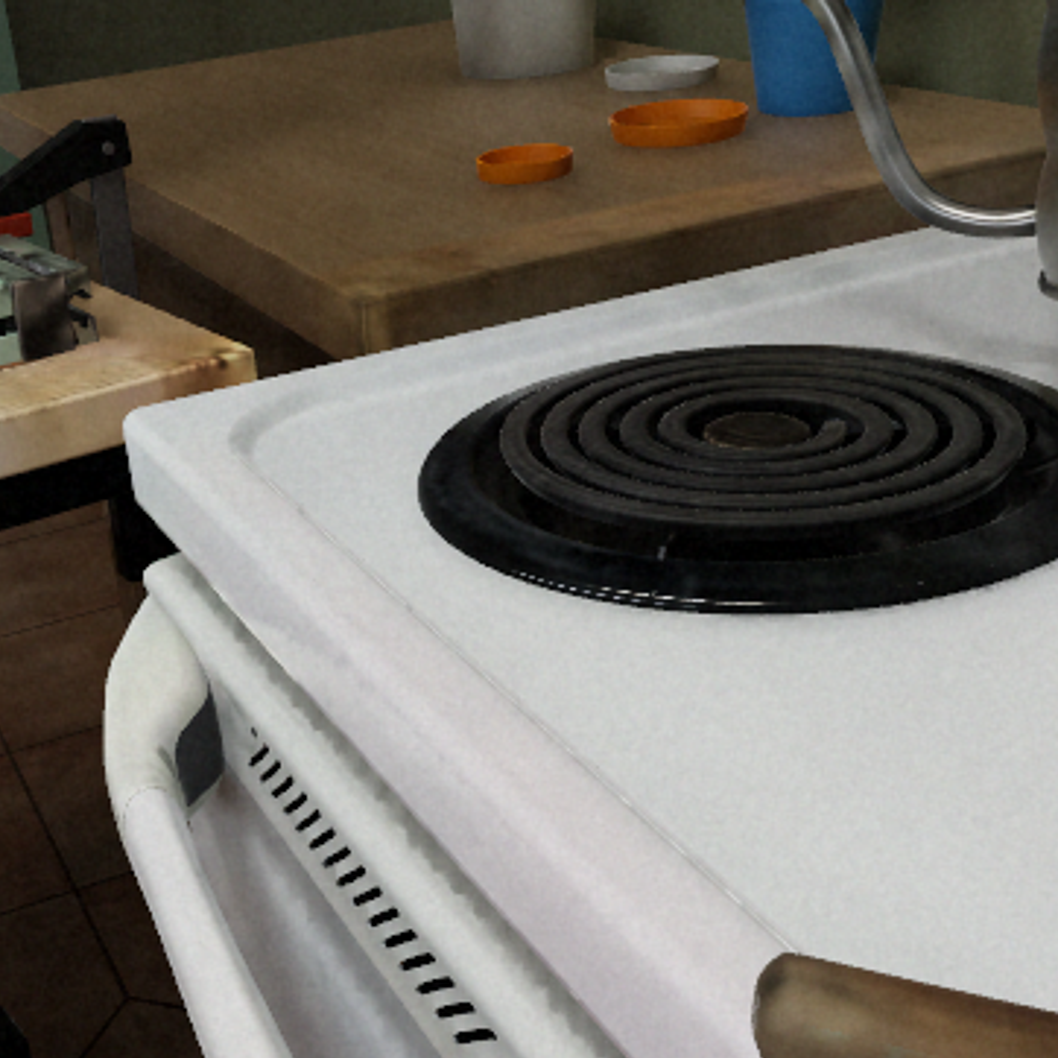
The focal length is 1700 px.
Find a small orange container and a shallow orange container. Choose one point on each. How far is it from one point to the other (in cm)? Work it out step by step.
Small orange container: pixel (492, 162), depth ≈ 106.7 cm
Shallow orange container: pixel (667, 115), depth ≈ 114.4 cm
Difference across the image ≈ 13.5 cm
Depth difference = 114.4 − 106.7 = 7.7 cm
Distance = √(difference across the image² + depth difference²) = √(13.5² + 7.7²) = 15.5 cm
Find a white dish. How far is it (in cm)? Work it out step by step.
Pixel: (641, 68)
Edge pixels: (604, 73), (718, 73)
Size in the image = 718 − 604 = 114 px
Real size ≈ 9.1 cm
Distance = focal length × real size ÷ size in the image = 1700 × 9.1 ÷ 114 = 135.7 cm
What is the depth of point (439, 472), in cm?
48.5
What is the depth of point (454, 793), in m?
0.353
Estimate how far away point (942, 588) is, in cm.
39.6
